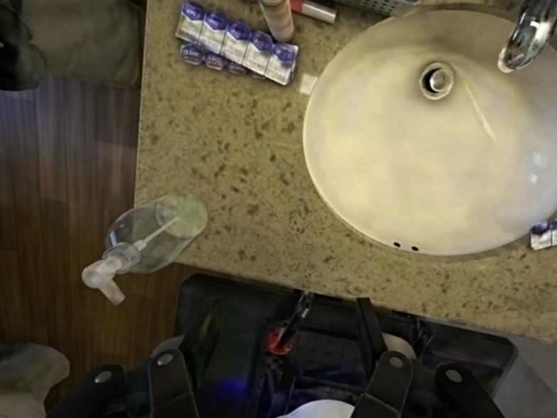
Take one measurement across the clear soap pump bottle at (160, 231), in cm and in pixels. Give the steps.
True span ~ 7.4 cm
Opposite edges: (135, 206), (182, 253)
Span in pixels = sqrt((182 - 135)**2 + (253 - 206)**2) = 66 px
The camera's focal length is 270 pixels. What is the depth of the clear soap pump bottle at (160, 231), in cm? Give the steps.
Depth = focal length * true span / span in pixels = 270 * 7.4 / 66 = 30.3 cm
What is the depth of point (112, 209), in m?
1.297
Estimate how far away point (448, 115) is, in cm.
50.8
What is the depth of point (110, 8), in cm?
90.4
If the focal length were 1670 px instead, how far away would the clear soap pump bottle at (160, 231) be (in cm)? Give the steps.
Depth = focal length * true span / span in pixels = 1670 * 7.4 / 66 = 187.2 cm
